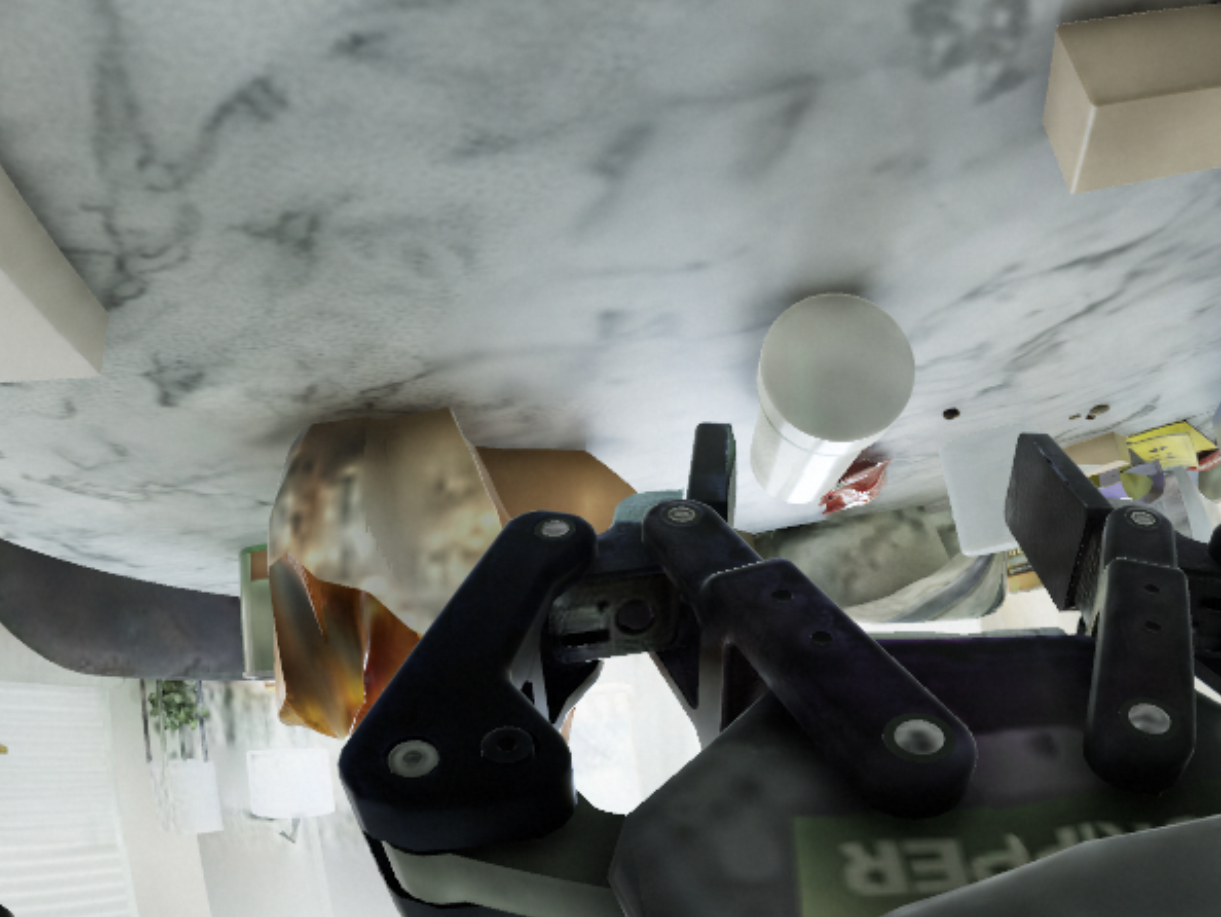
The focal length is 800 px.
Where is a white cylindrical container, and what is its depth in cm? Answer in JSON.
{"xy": [786, 469], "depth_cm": 20.6}
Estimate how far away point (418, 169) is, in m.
0.11
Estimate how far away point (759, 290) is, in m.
0.17
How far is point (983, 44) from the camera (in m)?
0.10
